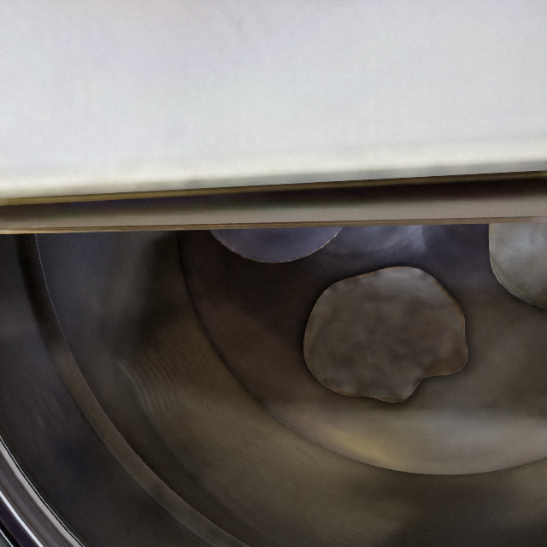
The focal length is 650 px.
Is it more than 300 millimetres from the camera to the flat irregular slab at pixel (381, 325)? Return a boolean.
true
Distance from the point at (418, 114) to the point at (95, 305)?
Somewhere around 291 millimetres.
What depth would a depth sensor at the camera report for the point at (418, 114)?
I'd say 193 millimetres.
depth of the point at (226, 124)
206 millimetres or so.
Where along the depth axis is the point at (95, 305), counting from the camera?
Close to 425 millimetres.
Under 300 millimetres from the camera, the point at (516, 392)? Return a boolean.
false
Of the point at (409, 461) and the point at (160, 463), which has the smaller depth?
Pretty sure it's the point at (160, 463).
